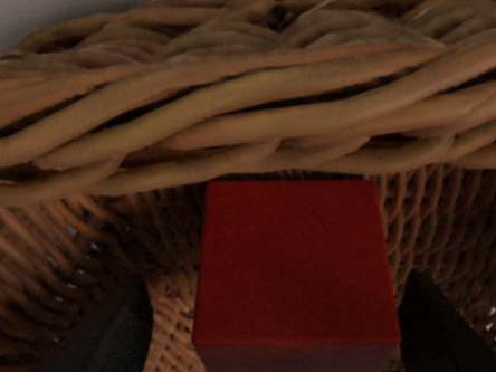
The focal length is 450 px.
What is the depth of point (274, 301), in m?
0.110
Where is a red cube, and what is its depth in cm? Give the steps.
Location: (266, 288)
Edges: (196, 286), (391, 285)
Apparent size = sqrt((391 - 196)^2 + (286 - 285)^2) = 195 px
Real size: about 4.9 cm
Depth = focal length * real size / apparent size = 450 * 4.9 / 195 = 11.3 cm
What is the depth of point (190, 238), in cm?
16.6
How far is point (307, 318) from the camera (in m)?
0.108
